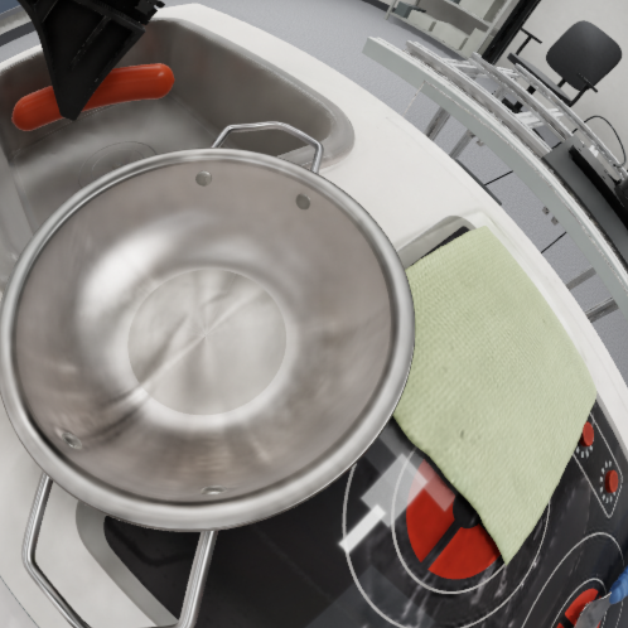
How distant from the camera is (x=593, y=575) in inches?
3.46

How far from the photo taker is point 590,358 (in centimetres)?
14.8

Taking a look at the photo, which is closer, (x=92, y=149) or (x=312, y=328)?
(x=312, y=328)

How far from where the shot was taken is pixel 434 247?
0.13 meters

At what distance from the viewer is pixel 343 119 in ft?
0.52

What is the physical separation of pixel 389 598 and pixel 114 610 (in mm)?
79

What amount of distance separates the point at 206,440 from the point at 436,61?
404mm

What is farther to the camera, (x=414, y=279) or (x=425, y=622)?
(x=414, y=279)

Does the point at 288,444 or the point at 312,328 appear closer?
the point at 288,444

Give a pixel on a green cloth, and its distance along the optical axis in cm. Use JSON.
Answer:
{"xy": [492, 395], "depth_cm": 10.5}

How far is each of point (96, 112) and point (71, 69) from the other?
0.307 ft

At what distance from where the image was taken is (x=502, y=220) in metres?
0.17

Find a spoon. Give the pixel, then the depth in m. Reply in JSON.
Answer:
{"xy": [592, 617], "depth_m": 0.075}

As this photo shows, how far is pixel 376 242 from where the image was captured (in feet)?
0.28

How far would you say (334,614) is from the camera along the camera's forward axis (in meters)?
0.07

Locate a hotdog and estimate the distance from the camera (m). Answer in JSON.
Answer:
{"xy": [125, 81], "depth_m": 0.164}

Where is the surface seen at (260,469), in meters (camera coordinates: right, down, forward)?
(-0.011, 0.032, 0.065)

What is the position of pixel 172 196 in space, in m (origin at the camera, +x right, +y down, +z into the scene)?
(-0.044, -0.038, 0.097)

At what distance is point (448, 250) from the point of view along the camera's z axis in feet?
0.43

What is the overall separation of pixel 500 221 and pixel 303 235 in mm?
129

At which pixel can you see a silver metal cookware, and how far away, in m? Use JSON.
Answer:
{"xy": [188, 382], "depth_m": 0.085}
